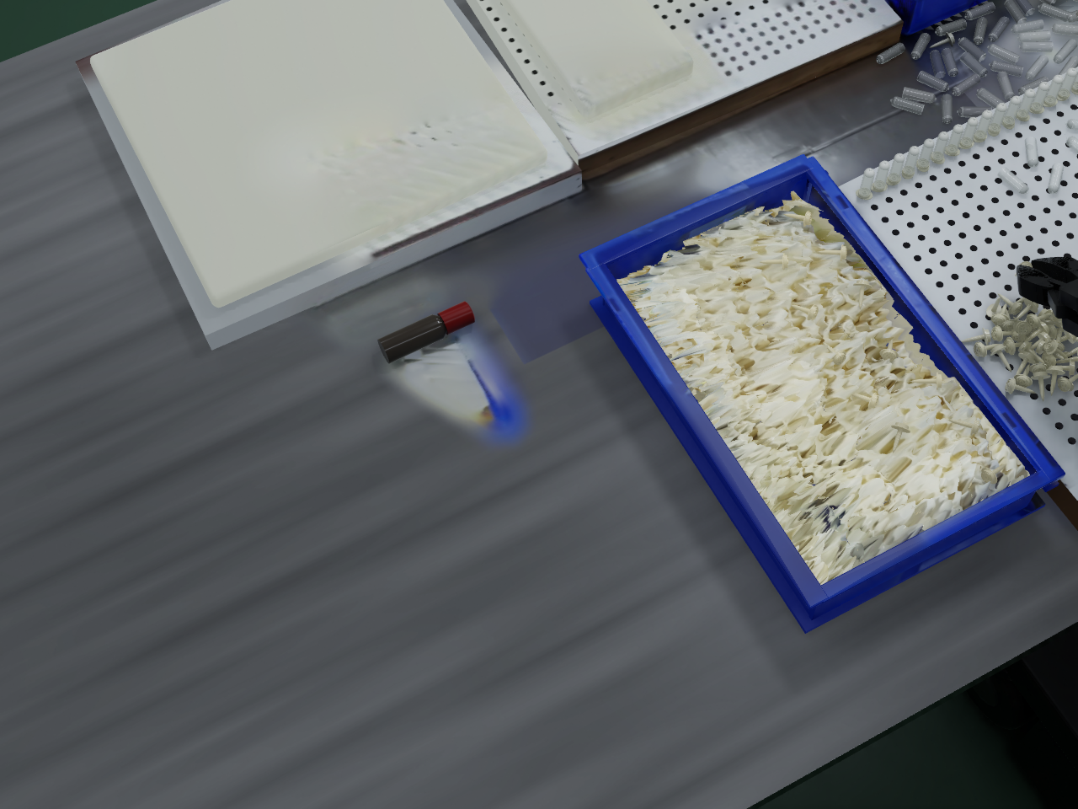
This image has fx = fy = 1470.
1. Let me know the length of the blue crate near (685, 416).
approximately 1.8 feet
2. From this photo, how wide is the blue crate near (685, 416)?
approximately 1.2 feet
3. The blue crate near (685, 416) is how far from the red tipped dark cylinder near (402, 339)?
approximately 1.3 feet
